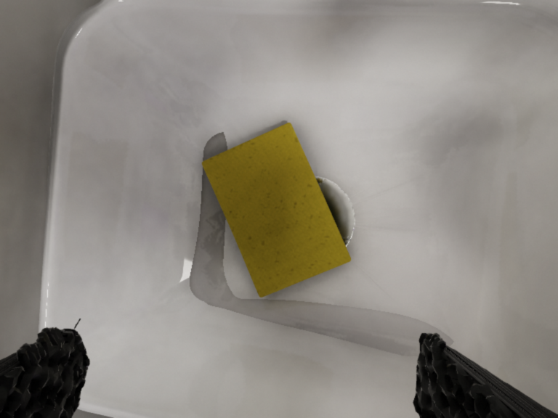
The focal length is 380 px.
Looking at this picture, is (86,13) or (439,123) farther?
(439,123)

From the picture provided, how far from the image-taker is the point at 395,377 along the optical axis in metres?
0.258

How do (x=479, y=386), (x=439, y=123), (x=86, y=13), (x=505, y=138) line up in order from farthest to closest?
(x=439, y=123)
(x=505, y=138)
(x=86, y=13)
(x=479, y=386)

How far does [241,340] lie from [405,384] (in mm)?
117

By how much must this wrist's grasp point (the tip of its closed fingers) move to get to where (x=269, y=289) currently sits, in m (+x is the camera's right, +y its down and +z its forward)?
(0.000, 0.024, 0.186)

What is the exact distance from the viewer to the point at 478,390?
0.069 m

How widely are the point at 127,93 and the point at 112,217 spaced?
90 mm

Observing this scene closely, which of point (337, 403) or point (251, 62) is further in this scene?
point (251, 62)

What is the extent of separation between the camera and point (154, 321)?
29.2 cm

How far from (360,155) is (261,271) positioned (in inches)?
4.55

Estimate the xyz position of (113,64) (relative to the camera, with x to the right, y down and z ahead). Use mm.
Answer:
(-112, -98, 258)

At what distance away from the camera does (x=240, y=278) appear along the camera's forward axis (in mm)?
306

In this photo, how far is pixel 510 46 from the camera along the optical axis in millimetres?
213

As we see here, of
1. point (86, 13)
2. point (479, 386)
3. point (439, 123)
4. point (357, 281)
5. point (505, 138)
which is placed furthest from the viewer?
point (357, 281)

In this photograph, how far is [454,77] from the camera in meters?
0.247

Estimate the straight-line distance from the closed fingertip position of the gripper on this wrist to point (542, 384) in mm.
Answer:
197

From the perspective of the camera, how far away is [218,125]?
1.004ft

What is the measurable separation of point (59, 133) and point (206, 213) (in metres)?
0.118

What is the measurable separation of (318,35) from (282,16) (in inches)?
1.00

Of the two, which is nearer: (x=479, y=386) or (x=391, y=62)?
(x=479, y=386)

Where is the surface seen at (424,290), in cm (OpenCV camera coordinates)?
(10.7, 6.0, 27.8)

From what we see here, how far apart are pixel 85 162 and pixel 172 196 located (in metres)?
0.071

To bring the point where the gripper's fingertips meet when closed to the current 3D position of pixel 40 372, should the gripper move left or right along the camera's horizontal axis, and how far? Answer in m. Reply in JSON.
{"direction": "left", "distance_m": 0.041}

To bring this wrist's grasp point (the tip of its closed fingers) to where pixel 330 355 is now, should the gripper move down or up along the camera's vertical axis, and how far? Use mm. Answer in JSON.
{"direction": "down", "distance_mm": 69}

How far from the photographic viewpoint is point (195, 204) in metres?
0.307

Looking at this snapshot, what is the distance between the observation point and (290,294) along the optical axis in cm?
29.8

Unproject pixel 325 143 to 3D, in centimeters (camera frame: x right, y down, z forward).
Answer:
(3.6, -5.1, 29.5)
